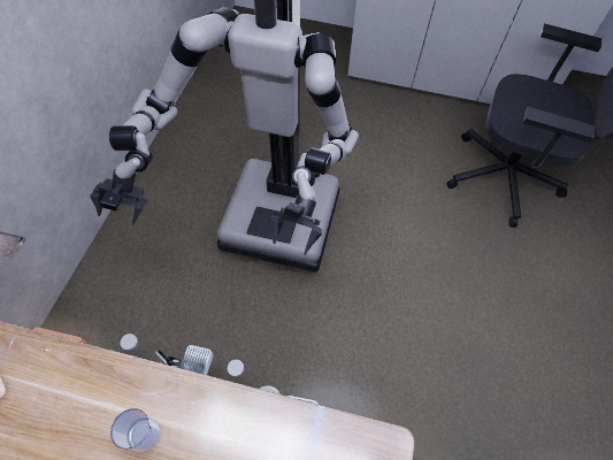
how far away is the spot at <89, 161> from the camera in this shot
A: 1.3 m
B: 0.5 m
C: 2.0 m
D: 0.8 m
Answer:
C: 2.0 m
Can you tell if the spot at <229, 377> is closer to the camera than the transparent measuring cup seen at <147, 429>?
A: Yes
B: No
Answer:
B: No
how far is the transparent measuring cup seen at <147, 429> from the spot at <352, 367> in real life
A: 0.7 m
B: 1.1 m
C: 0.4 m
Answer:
B: 1.1 m
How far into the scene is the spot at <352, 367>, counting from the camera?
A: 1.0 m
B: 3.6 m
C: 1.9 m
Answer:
C: 1.9 m
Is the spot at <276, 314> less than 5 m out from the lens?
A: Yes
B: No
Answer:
A: Yes
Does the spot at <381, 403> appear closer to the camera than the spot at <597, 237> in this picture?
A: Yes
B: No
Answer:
A: Yes
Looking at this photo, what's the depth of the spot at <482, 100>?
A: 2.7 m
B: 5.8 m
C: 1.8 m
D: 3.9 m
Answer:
A: 2.7 m
